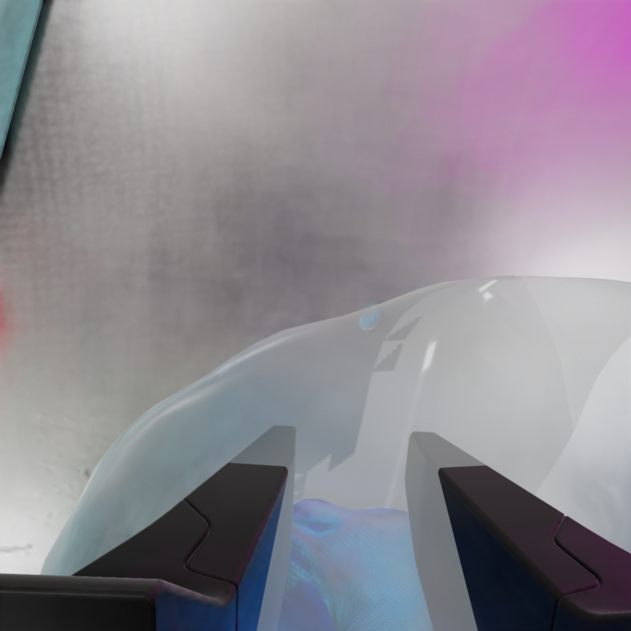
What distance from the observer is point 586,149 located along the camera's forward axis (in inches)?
5.37

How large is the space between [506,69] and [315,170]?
0.148ft

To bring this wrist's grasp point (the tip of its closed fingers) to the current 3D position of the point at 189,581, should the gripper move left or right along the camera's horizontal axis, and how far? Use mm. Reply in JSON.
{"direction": "left", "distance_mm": 17}

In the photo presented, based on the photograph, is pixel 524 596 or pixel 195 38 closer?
pixel 524 596

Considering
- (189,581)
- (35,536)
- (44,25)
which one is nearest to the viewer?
(189,581)

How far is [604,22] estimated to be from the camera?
130mm

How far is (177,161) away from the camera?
13.5 cm

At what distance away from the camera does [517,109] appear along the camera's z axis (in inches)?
5.27

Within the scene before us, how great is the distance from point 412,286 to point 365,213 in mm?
20

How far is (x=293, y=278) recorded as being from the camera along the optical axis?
143 millimetres

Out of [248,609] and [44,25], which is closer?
[248,609]

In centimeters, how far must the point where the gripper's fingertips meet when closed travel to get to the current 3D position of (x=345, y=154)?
6.5

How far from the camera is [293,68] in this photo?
0.430 feet

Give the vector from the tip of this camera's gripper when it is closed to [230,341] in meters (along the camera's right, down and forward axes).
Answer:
(-0.026, -0.019, 0.037)

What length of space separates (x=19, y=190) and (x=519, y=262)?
0.368 feet

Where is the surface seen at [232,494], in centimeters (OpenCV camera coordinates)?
(-1.0, 2.2, 7.5)

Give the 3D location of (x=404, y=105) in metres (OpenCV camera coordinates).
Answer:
(0.019, -0.045, 0.133)

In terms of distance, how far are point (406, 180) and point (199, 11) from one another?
5.5 centimetres

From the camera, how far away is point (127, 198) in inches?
5.41

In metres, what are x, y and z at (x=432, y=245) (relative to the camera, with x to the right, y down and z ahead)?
(0.026, -0.016, 0.141)

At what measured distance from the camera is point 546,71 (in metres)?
0.132

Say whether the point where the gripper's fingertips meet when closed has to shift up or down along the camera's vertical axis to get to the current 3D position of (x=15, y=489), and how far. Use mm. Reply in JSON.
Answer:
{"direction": "down", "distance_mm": 18}

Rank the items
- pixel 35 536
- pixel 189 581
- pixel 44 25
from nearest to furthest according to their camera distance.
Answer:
1. pixel 189 581
2. pixel 44 25
3. pixel 35 536

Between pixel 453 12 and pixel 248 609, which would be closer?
pixel 248 609

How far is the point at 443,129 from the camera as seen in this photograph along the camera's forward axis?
0.442 ft

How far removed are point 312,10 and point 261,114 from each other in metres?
0.023

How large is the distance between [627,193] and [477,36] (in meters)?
0.048
